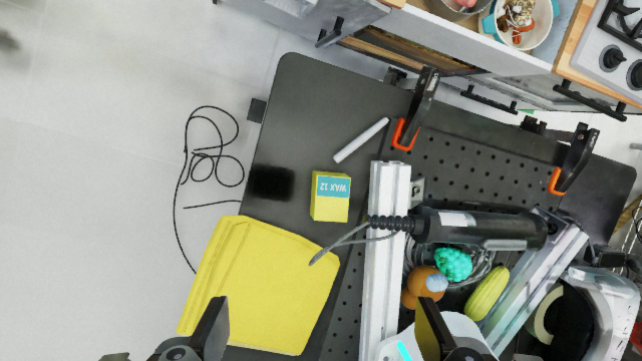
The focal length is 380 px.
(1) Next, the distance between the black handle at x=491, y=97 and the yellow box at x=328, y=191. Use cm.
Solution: 94.8 cm
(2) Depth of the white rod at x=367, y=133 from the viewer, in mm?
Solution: 488 mm
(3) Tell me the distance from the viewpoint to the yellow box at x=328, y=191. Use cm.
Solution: 47.5 cm
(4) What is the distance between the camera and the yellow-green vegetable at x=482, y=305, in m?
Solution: 0.547 m
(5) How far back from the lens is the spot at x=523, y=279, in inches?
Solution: 21.8 in
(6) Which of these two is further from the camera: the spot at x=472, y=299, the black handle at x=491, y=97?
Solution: the black handle at x=491, y=97
